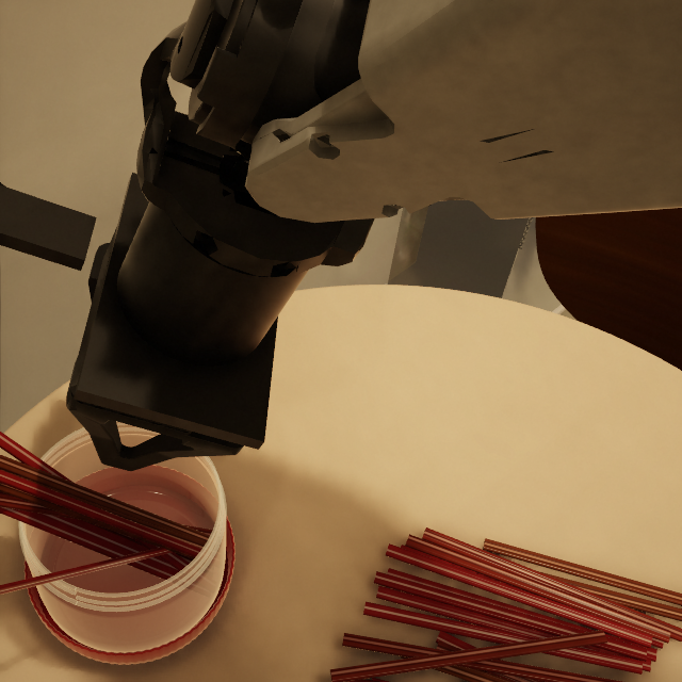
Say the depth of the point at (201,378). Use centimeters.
approx. 34.2 centimetres

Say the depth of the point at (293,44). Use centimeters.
approx. 24.0 centimetres

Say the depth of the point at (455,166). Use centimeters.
approx. 23.0 centimetres

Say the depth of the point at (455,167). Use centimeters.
approx. 23.0 centimetres

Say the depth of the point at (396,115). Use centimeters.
approx. 21.5 centimetres

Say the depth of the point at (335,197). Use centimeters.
approx. 25.3 centimetres

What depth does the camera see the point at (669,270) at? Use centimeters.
approx. 82.7 centimetres

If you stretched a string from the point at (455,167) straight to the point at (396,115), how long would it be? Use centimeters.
approx. 2.3 centimetres

